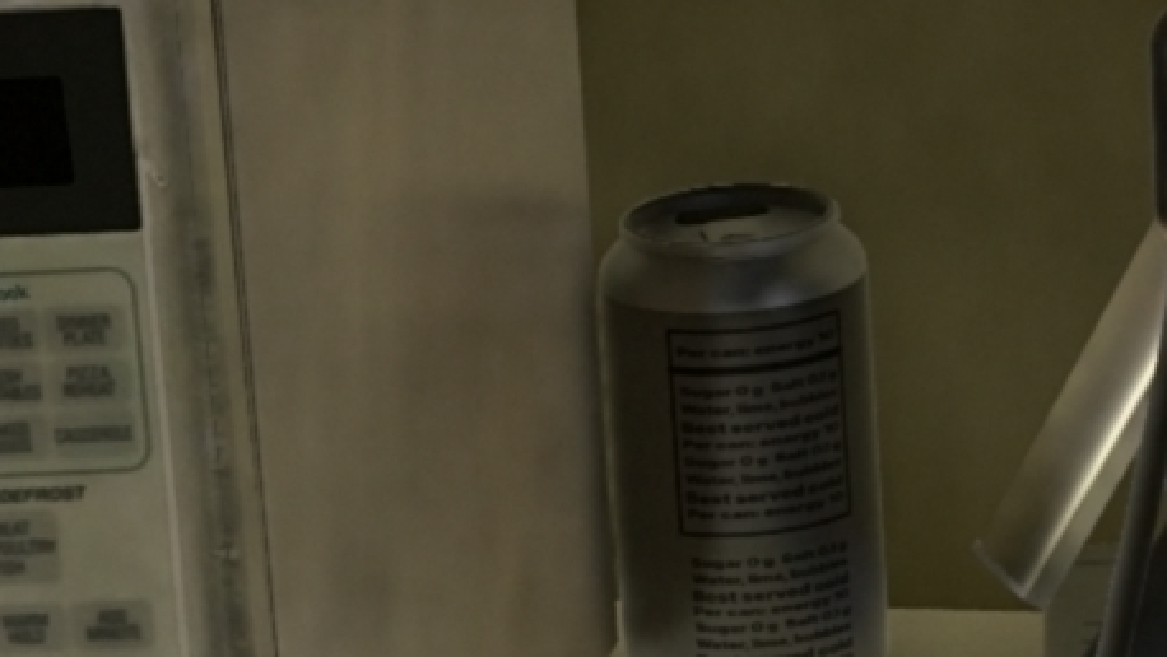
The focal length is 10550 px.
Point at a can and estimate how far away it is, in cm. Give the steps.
Pixel: (694, 469)
Edges: (611, 459), (878, 443)
Span in the image = √((878 - 611)² + (459 - 443)²) = 267 px
Actual span ≈ 6.6 cm
Depth = focal length · actual span / span in the image = 10550 · 6.6 / 267 = 260.8 cm
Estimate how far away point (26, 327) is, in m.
2.200
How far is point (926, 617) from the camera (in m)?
2.663
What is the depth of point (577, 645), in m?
2.559
